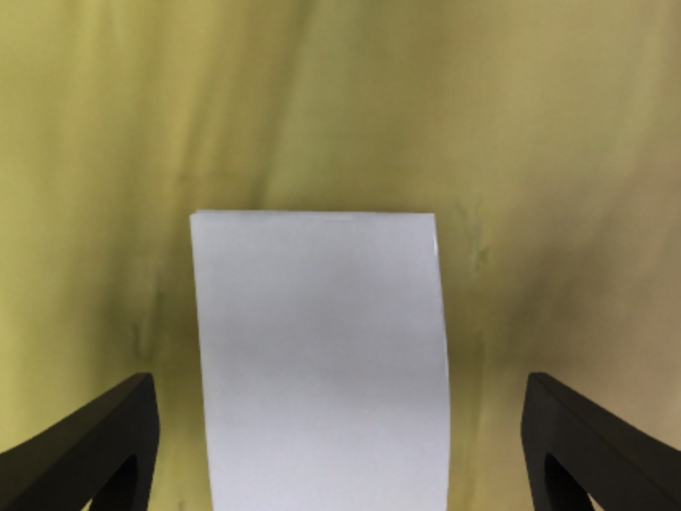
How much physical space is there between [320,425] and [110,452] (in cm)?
6.4

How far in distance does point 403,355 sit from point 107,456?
6.8 centimetres

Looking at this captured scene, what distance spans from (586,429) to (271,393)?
0.244ft

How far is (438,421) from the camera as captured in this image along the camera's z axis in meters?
0.162

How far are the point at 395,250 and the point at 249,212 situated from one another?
2.9 cm

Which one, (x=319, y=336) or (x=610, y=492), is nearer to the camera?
(x=610, y=492)

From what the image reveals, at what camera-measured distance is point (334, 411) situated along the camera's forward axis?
0.524 feet

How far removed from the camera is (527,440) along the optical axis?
0.425 ft

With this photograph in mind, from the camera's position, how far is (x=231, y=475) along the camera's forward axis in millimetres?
167

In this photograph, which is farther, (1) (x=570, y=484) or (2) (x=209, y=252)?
(2) (x=209, y=252)

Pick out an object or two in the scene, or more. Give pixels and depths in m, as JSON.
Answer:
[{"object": "white cloth", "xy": [328, 293], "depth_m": 0.144}]

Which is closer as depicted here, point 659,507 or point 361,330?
point 659,507

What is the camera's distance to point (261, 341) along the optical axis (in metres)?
0.149

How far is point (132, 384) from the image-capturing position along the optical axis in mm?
119

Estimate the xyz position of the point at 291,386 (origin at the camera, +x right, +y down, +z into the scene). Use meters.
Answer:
(-0.010, 0.028, 0.156)

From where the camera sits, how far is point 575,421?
0.105 m

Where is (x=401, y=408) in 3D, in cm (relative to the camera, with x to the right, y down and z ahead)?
(1.3, 3.4, 15.9)

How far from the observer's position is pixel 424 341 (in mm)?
151
